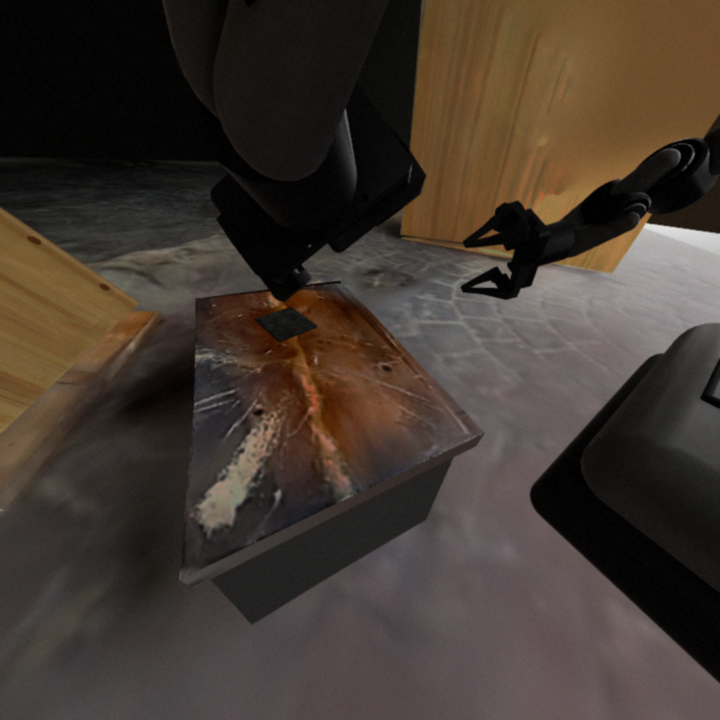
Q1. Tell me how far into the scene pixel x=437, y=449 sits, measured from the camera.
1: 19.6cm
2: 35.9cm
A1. 1

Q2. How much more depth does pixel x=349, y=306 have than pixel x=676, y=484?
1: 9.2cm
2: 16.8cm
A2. 2

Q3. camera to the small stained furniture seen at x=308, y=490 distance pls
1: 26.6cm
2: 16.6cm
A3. 2

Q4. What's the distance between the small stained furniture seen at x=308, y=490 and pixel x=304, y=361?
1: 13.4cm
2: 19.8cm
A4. 1

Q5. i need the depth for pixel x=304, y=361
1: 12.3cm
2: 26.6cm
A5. 2

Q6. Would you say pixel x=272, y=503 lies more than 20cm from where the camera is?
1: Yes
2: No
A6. 2

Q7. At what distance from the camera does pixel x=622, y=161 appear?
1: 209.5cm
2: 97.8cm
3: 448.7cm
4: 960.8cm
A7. 2

